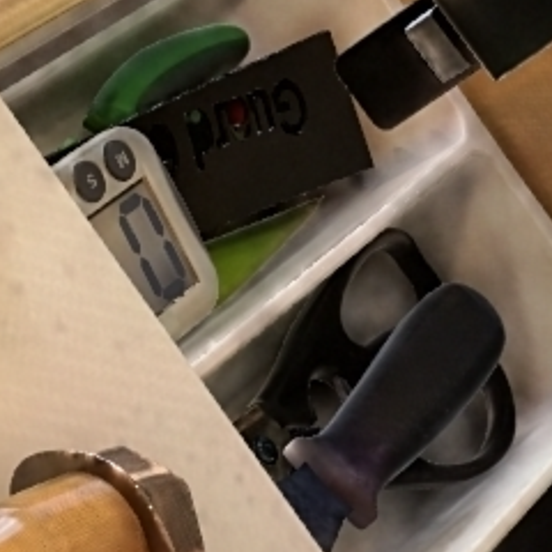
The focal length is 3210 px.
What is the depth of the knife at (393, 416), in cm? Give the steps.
Real size ≈ 2.7 cm
Edge pixels: (358, 384), (427, 447)
Size in pixels = √((427 − 358)² + (447 − 384)²) = 93 px
Depth = focal length × real size ÷ size in pixels = 3210 × 2.7 ÷ 93 = 93.2 cm
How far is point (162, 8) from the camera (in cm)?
100.1
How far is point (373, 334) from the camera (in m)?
1.01
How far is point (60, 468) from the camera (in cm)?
61.0
